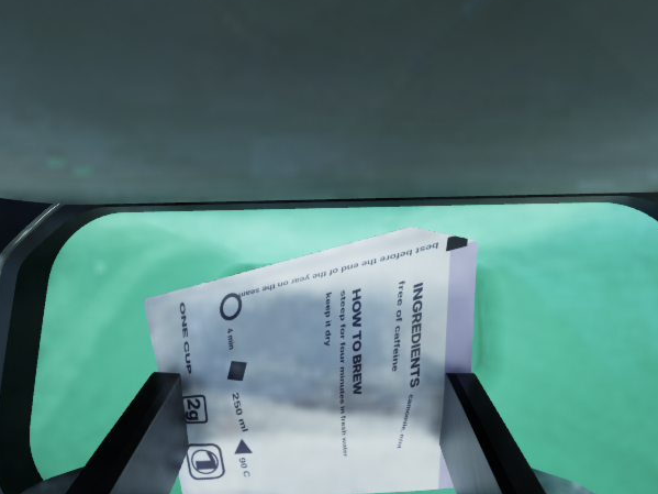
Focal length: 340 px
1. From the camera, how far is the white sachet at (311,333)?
3.3 inches.
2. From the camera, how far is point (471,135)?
2.6 inches.
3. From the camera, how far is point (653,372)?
5.2 inches.
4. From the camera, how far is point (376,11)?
1.4 inches.
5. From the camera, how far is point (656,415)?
5.1 inches.
